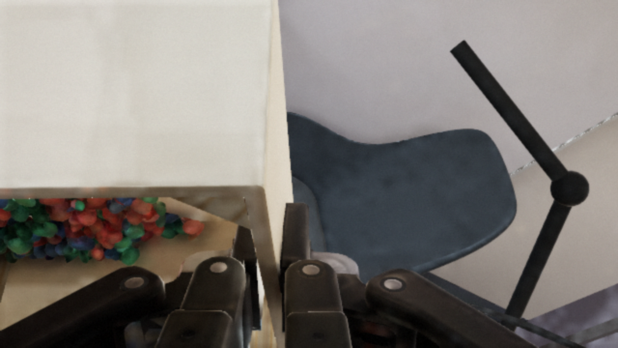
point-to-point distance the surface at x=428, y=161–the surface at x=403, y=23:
0.45 m
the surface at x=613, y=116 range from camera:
1.85 m
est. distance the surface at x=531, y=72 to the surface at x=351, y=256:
0.73 m
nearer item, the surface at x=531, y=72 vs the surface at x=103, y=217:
the surface at x=103, y=217
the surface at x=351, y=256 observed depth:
1.69 m
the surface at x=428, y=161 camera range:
1.77 m
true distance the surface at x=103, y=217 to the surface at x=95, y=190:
0.12 m
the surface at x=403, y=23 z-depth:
1.51 m
